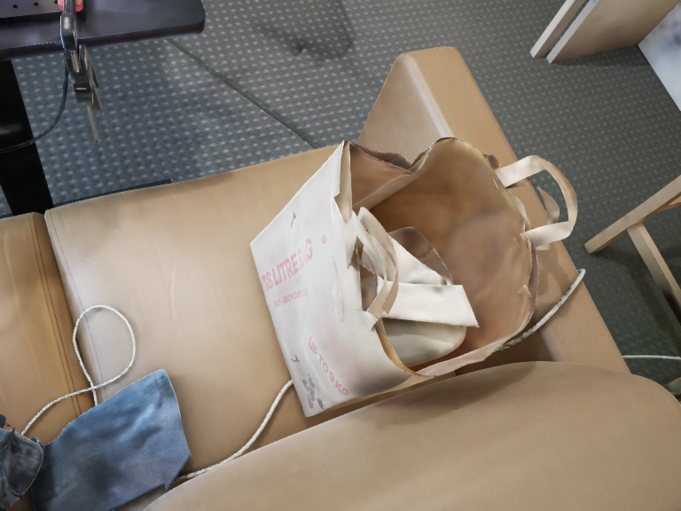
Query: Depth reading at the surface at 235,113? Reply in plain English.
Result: Close to 176.7 centimeters.
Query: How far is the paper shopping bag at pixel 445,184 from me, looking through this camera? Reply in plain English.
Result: Estimated at 91.5 centimeters.
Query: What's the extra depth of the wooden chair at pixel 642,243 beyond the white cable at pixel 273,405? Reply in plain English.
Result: By about 71.4 centimeters.
